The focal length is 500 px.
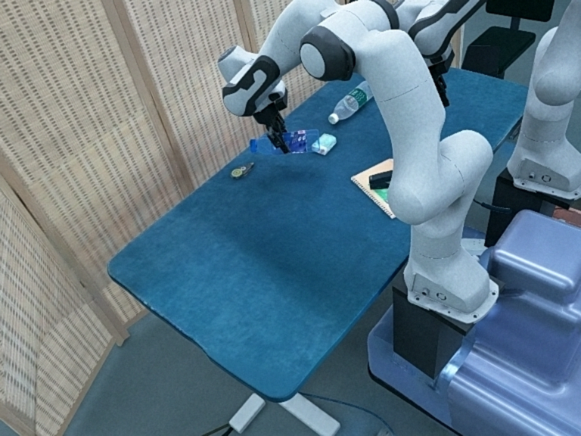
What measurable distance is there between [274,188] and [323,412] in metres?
0.805

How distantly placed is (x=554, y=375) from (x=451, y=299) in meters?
0.471

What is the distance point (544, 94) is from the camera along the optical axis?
3.763 ft

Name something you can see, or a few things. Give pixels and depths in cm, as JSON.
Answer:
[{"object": "clear bottle", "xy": [343, 111], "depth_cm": 173.1}, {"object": "blue bottle", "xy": [309, 138], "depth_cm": 149.5}]

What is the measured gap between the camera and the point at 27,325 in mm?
1609

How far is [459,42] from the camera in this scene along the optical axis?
2.108m

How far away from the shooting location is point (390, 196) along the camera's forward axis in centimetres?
95.6

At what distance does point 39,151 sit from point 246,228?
2.203 feet

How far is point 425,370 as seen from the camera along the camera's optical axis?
4.630 ft

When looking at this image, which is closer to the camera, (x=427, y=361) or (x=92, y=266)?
(x=427, y=361)

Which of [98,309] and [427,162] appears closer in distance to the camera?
[427,162]

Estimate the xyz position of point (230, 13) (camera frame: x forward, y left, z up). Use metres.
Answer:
(1.799, 0.217, 0.740)

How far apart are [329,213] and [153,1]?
86.0cm

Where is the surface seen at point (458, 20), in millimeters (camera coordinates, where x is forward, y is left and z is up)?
(1131, -382, 448)

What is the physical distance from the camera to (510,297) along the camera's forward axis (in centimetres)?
126.4

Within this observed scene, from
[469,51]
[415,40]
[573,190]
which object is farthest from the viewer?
[469,51]

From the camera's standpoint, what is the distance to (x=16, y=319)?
5.130 feet

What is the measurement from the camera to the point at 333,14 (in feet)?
3.130
